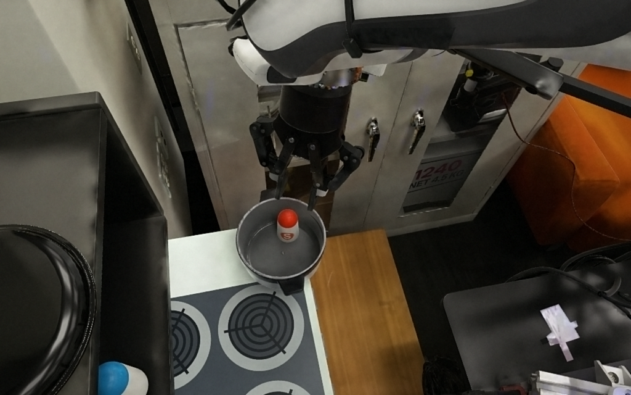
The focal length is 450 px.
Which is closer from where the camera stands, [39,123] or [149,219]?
[39,123]

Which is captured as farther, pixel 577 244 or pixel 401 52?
pixel 577 244

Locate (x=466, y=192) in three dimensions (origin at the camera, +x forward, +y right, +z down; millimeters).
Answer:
(1461, 495, -15)

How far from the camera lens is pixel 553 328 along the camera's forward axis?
2.465 feet

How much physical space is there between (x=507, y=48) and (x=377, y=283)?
1051 mm

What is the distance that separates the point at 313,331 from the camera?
617mm

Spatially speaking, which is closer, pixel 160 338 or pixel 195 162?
pixel 160 338

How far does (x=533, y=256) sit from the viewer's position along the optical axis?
1.615 metres

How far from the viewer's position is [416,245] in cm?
162.1

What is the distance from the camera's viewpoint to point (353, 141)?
106.0 cm

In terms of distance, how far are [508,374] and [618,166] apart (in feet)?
3.140

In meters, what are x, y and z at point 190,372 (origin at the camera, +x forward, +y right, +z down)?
(0.585, -0.164, 0.229)

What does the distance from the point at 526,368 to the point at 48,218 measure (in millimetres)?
718

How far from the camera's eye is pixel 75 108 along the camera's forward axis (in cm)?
32.4

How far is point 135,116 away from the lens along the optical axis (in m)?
1.012

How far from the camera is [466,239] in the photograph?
5.378 feet

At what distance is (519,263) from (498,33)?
62.15 inches
